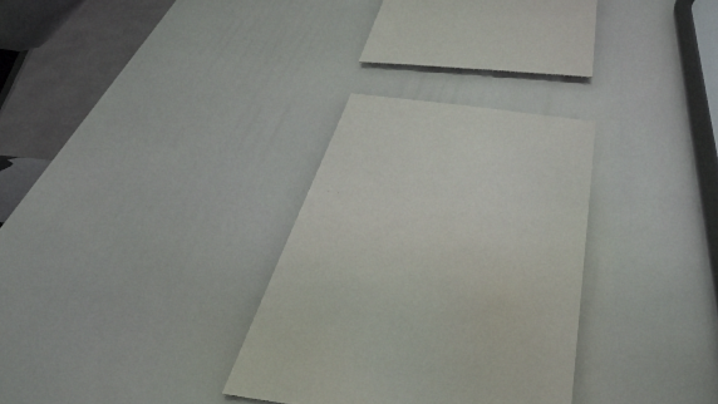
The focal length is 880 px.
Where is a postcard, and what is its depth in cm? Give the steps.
Position in the image: (401, 206)
Edges: (286, 243), (582, 285)
Apparent span = sqrt((582 - 286)^2 + (285 - 243)^2) = 299 px
True span ≈ 9.3 cm
Distance = focal length * true span / apparent span = 880 * 9.3 / 299 = 27.4 cm
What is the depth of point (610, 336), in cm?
25.0
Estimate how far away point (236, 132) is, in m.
0.33
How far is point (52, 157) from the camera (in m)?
1.54
